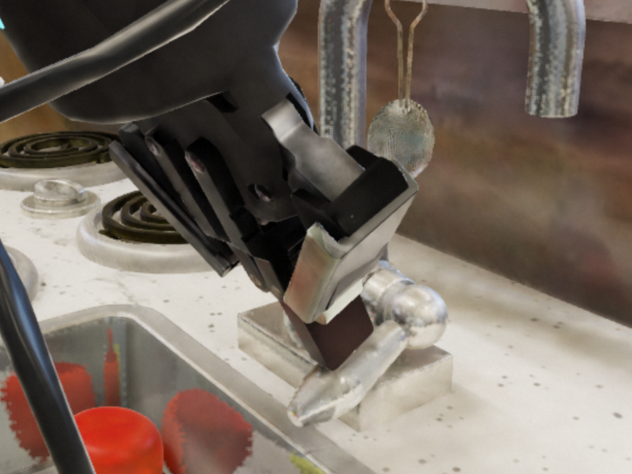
[INFO] depth margin the round grey utensil at pixel (400, 136) over the spot at (224, 157): 197 millimeters
[INFO] the stove knob at pixel (72, 193) z-depth: 588 millimeters
[INFO] how much farther the spot at (195, 350) is than the spot at (340, 101): 65 millimeters
[INFO] sensor-to-spot at (500, 155) distance: 460 millimeters
